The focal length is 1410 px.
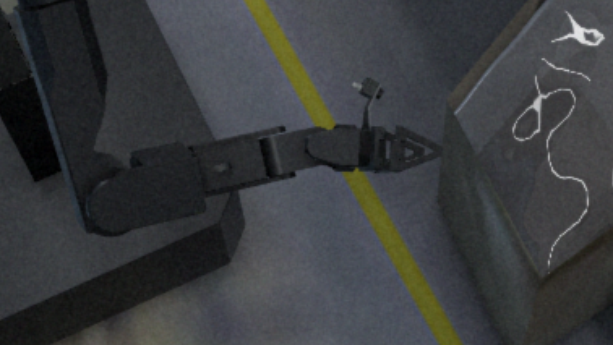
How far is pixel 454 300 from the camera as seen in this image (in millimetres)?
2786

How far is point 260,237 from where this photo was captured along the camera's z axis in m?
2.863

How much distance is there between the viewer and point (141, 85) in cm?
274.1

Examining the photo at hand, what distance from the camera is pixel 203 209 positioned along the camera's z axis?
198.2cm

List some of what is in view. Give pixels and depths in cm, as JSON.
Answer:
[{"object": "waste carton", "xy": [592, 287], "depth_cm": 254.8}]

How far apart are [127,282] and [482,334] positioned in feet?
2.291

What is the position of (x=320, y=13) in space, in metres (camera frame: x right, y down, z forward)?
(0.030, -0.347, 3.080)

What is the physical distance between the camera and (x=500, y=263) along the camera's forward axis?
8.265ft

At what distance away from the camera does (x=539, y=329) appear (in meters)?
2.560

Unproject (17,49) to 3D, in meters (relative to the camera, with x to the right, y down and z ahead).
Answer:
(-0.468, -0.199, 2.276)

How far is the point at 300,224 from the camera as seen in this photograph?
287.1 centimetres

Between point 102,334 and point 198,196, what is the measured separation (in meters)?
0.902

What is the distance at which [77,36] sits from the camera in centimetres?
187.1

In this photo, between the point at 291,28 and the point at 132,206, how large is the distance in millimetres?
1201

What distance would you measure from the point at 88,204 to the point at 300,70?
1.170m
